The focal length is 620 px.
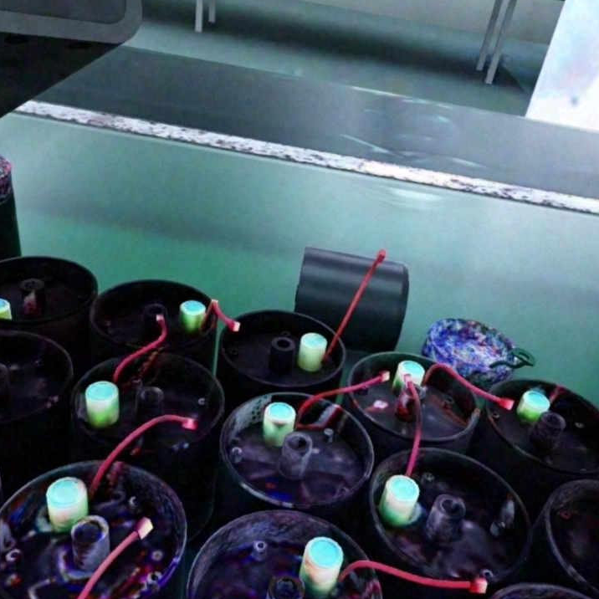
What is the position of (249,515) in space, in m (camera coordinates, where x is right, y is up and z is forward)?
(-0.021, -0.091, 0.259)

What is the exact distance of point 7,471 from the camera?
299mm

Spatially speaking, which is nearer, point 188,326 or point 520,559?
point 520,559

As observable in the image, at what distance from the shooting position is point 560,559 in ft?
0.863

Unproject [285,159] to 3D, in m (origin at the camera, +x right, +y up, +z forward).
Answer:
(-0.019, 0.187, 0.845)

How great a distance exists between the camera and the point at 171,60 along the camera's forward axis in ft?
4.083

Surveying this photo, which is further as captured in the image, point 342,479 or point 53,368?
point 53,368

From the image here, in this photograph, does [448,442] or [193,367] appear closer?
[448,442]

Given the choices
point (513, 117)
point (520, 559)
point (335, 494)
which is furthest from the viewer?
point (513, 117)

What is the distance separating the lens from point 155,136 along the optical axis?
0.844m

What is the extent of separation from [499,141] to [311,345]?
34.33 inches

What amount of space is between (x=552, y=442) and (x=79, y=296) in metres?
0.296

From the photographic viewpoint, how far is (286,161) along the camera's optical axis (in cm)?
84.1

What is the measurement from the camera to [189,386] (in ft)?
1.139

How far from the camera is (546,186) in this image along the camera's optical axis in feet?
3.084

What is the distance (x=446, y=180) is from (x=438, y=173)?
24 mm

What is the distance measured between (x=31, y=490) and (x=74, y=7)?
196 millimetres

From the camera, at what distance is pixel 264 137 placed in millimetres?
939

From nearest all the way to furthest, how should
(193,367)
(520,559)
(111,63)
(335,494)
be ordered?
(520,559) < (335,494) < (193,367) < (111,63)

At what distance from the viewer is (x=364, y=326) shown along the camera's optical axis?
1.493ft

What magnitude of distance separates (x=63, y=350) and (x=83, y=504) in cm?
10.0

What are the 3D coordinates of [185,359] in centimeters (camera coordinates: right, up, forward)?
(-6.3, -3.3, 34.0)

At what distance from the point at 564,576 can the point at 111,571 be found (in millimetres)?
190
